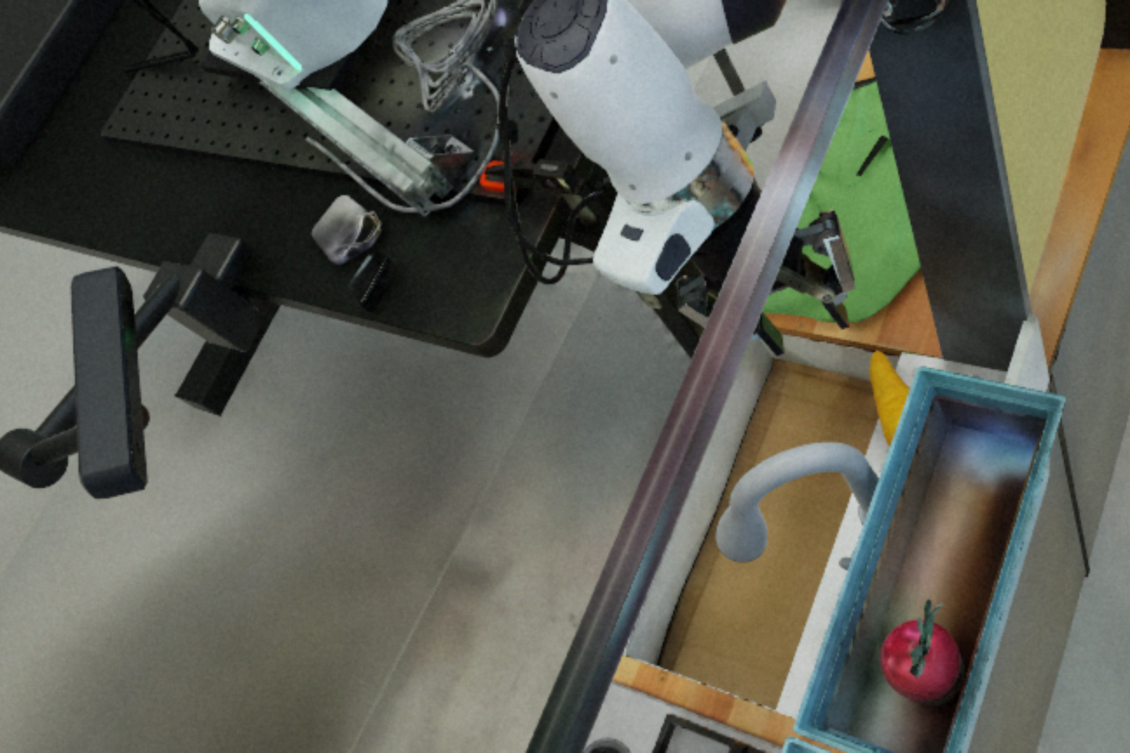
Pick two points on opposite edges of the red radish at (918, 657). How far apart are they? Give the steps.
True size ≈ 5.2 cm
Edges: (906, 621), (934, 700)
Size in pixels = √((934 − 906)² + (700 − 621)²) = 84 px
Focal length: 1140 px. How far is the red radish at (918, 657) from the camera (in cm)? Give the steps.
Distance = focal length × true size ÷ size in pixels = 1140 × 5.2 ÷ 84 = 70.6 cm
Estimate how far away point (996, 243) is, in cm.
76.7
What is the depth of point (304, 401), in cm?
201.9
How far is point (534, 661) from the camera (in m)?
1.629
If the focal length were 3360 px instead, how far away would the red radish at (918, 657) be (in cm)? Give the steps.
Distance = focal length × true size ÷ size in pixels = 3360 × 5.2 ÷ 84 = 208.0 cm
